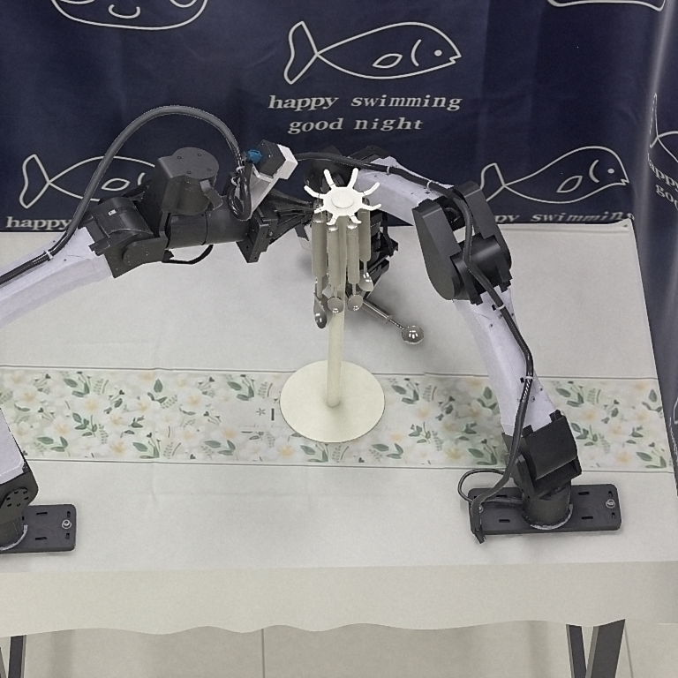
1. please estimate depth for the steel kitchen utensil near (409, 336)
10.9 feet
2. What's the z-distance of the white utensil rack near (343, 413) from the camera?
10.7 feet
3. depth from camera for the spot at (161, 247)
9.2 feet
